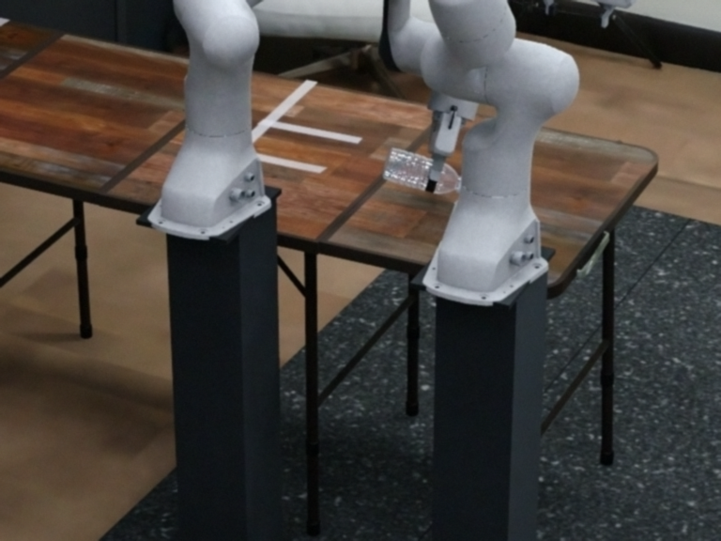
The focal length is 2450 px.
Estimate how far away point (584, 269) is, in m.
4.26
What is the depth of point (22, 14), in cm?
600.5
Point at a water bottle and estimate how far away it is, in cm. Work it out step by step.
Location: (405, 169)
Edge pixels: (385, 162), (458, 183)
Size in the image = sqrt((458 - 385)^2 + (183 - 162)^2) = 76 px
Physical size ≈ 13.8 cm
Depth = focal length * physical size / size in the image = 2450 * 13.8 / 76 = 444.9 cm
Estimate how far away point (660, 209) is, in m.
5.93
